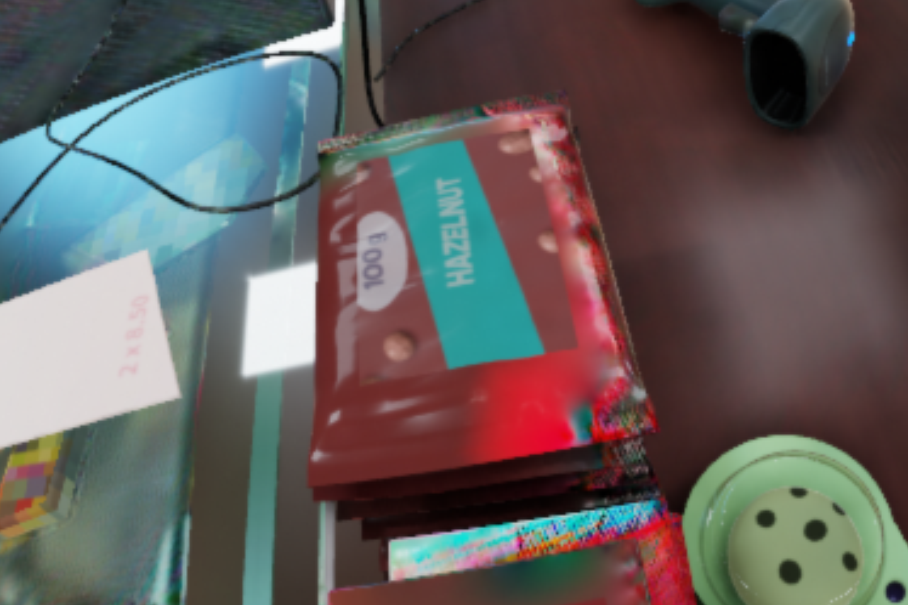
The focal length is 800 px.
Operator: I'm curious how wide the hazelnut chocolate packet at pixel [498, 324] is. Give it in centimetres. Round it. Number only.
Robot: 8
